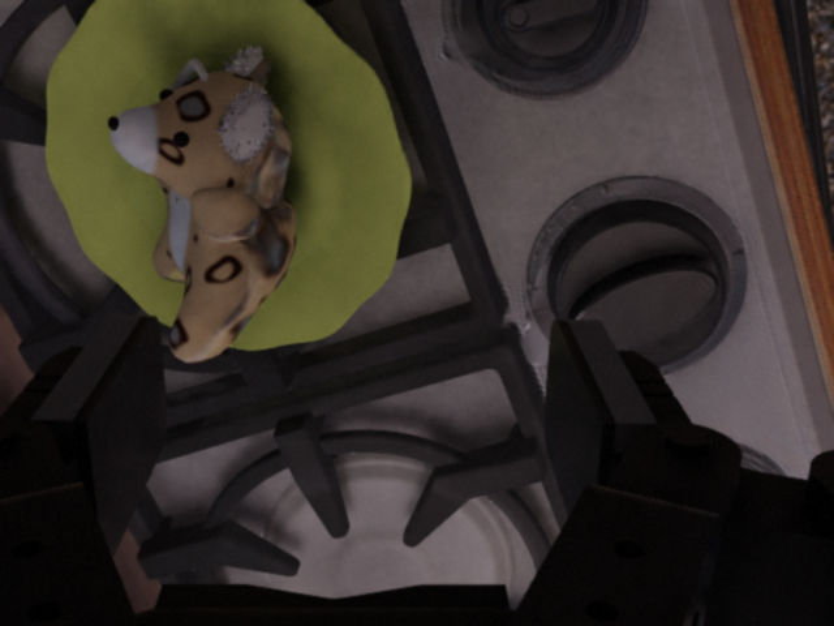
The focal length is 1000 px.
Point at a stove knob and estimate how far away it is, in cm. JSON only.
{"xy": [650, 291], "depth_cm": 25.2}
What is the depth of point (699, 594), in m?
0.085
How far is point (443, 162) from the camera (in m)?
0.257
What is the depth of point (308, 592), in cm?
32.2
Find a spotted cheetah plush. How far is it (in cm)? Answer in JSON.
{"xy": [222, 154], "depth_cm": 20.8}
